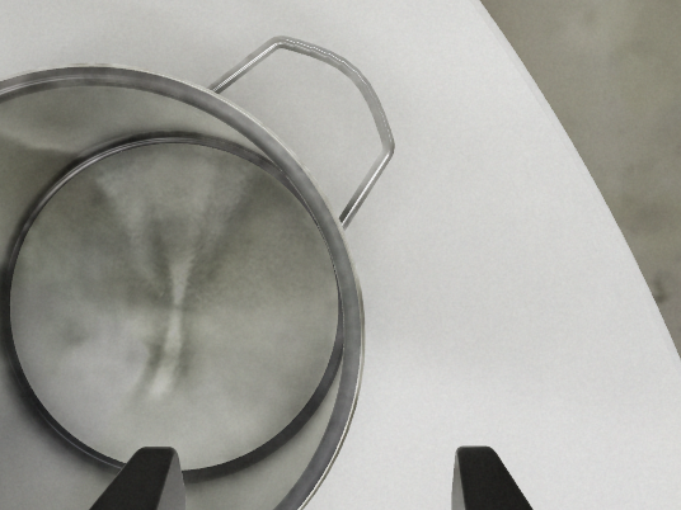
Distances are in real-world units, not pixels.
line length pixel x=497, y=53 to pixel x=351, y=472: 11 cm
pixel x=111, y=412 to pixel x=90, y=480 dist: 2 cm
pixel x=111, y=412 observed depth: 22 cm
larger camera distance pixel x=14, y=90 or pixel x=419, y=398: pixel x=419, y=398
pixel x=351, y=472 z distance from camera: 22 cm
